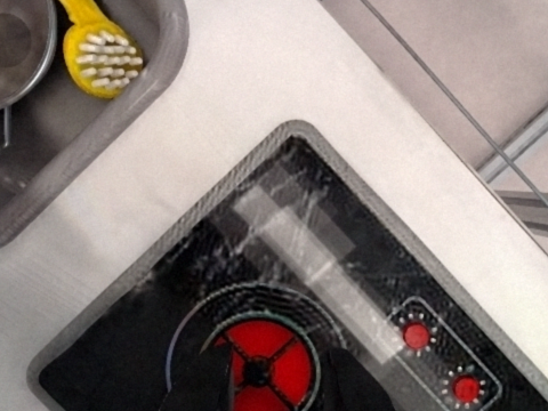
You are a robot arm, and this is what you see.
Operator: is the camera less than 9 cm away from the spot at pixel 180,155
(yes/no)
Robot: no
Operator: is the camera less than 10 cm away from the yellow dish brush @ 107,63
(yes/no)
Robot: no
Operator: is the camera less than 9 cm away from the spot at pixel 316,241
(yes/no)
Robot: no
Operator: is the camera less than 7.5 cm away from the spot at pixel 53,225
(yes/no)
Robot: no
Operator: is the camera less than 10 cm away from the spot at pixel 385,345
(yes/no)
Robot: no
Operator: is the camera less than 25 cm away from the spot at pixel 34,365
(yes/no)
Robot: yes
